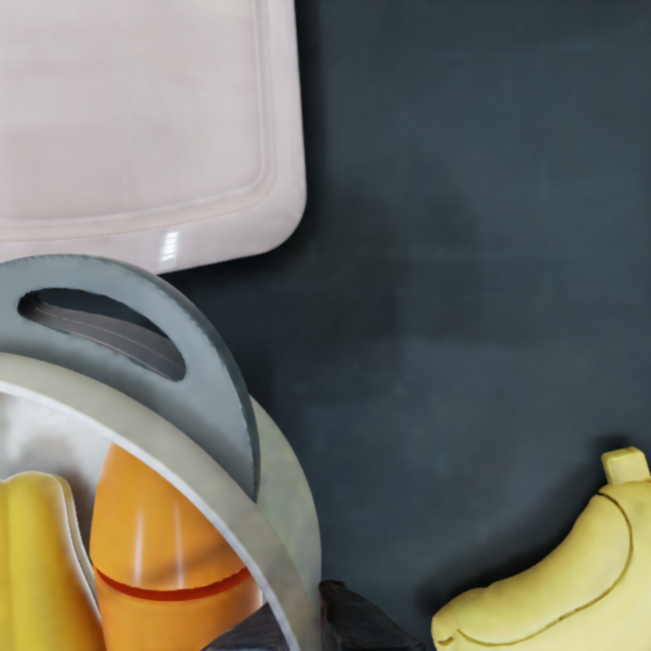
Query: Tell me the distance between the point at (634, 61) and the point at (89, 402). Report lengths in inches. Round it. Format: JSON
Result: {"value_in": 6}
Query: Along the optical axis, what's the offset from the point at (89, 402) to the point at (544, 368)? Report lengths in inches. Round it. Format: JSON
Result: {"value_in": 4}
Query: What's the distance to the point at (51, 71) from the camera position? Report lengths in inches. Round it. Format: JSON
Result: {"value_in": 6}
Query: What distance separates the point at (634, 61) from the camera? Report lengths in inches. Round it. Format: JSON
Result: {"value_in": 6}
Query: Estimate depth: the point at (272, 211). Report lengths in inches. Round it. Format: JSON
Result: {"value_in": 6}
Query: Give me the depth of the point at (314, 209). Report lengths in inches. Round it. Format: JSON
Result: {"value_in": 6}
Query: Let me know the depth of the point at (437, 635). Report lengths in inches. Round it. Format: JSON
Result: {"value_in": 7}
